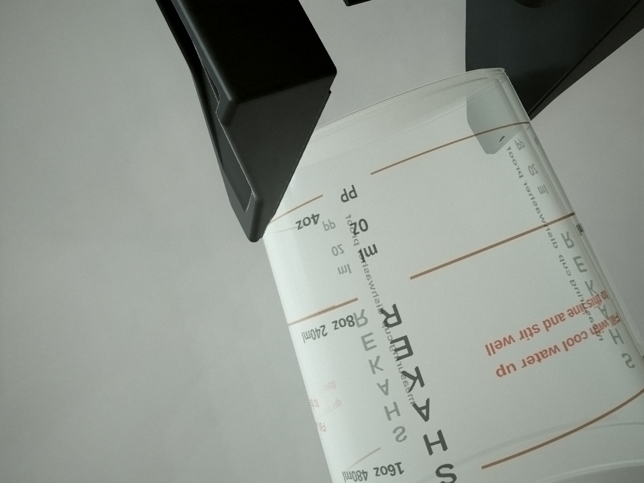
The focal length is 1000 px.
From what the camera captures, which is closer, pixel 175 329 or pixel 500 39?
pixel 500 39

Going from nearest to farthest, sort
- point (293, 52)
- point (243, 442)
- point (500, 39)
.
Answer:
point (293, 52), point (500, 39), point (243, 442)

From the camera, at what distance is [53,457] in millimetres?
331

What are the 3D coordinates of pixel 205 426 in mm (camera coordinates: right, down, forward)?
(-39, 62, 332)

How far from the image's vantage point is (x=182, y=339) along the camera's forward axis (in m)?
0.34

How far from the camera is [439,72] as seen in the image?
352 mm

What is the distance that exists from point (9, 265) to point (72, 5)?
9.7cm

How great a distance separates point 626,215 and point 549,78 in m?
0.12

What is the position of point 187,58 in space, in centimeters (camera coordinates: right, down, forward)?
(-3.0, -4.0, 21.9)

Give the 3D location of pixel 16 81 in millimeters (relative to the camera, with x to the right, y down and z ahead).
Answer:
(-109, -57, 355)

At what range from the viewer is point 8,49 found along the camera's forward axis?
357 mm

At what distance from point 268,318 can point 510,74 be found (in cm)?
12.8

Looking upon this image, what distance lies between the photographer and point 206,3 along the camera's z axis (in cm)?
16.9

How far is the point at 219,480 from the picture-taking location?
0.33 m

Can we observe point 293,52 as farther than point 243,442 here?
No

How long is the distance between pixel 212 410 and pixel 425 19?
0.16 meters

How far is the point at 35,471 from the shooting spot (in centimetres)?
33.0

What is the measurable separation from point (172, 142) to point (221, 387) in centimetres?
8.7

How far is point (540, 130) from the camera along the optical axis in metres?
0.35

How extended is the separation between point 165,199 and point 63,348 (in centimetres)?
6.2

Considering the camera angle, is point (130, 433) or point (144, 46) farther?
point (144, 46)

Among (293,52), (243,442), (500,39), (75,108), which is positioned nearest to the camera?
(293,52)

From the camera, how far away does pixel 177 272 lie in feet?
1.12
